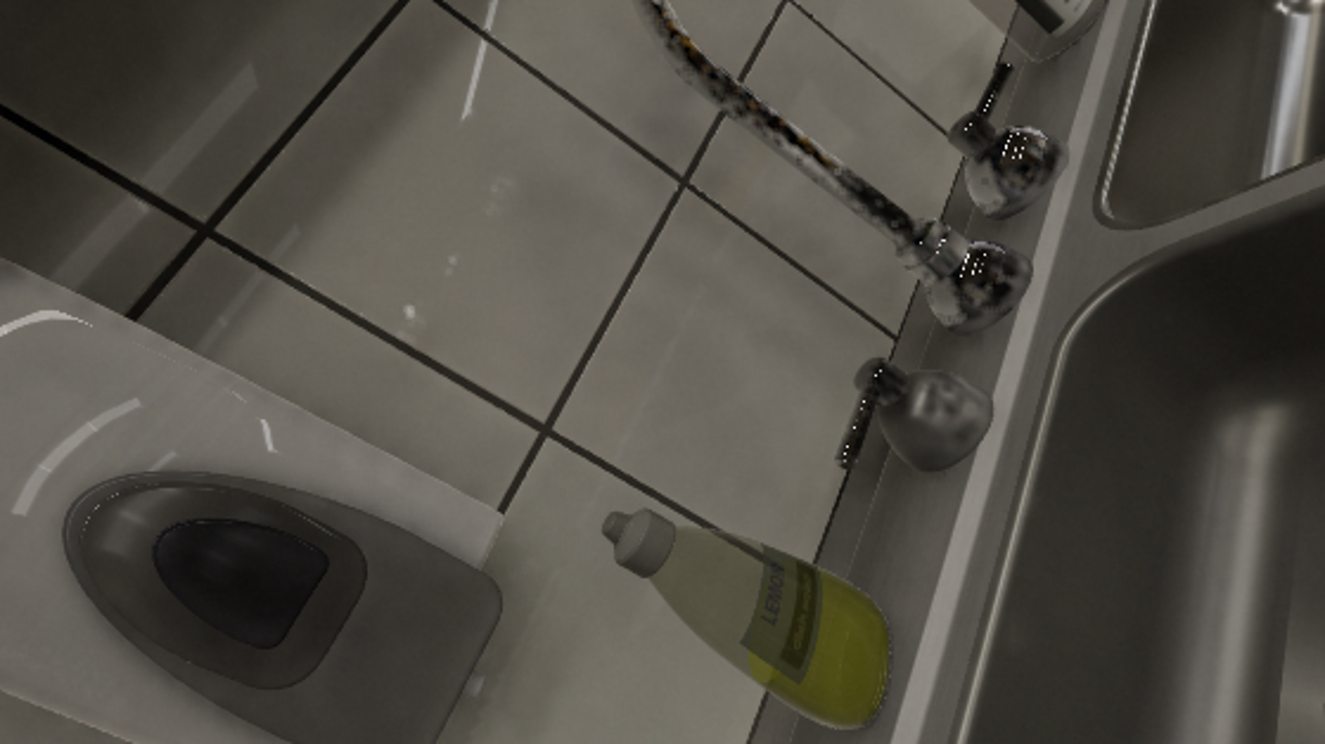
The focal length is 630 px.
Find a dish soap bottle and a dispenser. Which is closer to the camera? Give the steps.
Dish soap bottle: at (745, 603), depth ≈ 29.0 cm
Dispenser: at (347, 619), depth ≈ 21.7 cm
Depths: 21.7 < 29.0
Closer: dispenser
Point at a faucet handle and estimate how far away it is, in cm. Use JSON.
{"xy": [975, 136], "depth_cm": 41.2}
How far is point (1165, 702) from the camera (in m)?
0.30
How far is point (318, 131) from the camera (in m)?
0.35
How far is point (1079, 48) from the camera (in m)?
0.47
